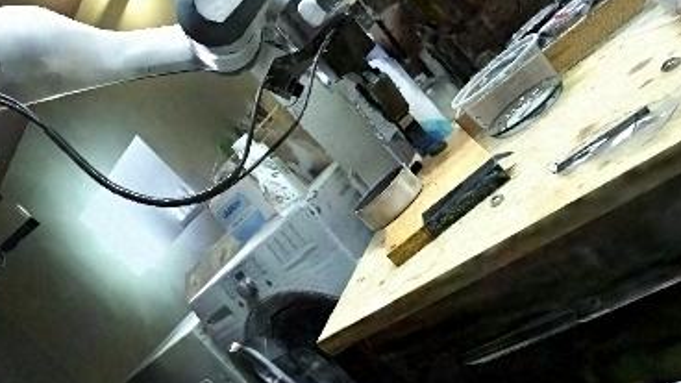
how far the clear plastic container located at (x=507, y=82) from the surface at (x=346, y=252)
Answer:
A string stretched from the clear plastic container located at (x=507, y=82) to the surface at (x=346, y=252) would measure 73.5 centimeters.
how far the surface at (x=222, y=317) from the surface at (x=193, y=369)
Answer:
A string stretched from the surface at (x=222, y=317) to the surface at (x=193, y=369) would measure 41.7 centimeters.
how far the surface at (x=411, y=259) from the surface at (x=137, y=73)
Answer:
A string stretched from the surface at (x=411, y=259) to the surface at (x=137, y=73) would measure 44.8 centimeters.
how far the surface at (x=465, y=256) from the surface at (x=613, y=315)
Answer:
A string stretched from the surface at (x=465, y=256) to the surface at (x=613, y=315) would measure 26.3 centimeters.
Say the depth of the surface at (x=465, y=256).
Answer:
The surface at (x=465, y=256) sits 37.7 centimeters from the camera.
For this photo, is the surface at (x=193, y=369) or the clear plastic container located at (x=507, y=82) closer to the camera?
Answer:
Between the surface at (x=193, y=369) and the clear plastic container located at (x=507, y=82), the one that comes first in depth is the clear plastic container located at (x=507, y=82).
How far off is the surface at (x=411, y=259) from whoever took this picture?
Answer:
In camera coordinates, the surface at (x=411, y=259) has a depth of 46.2 centimeters.
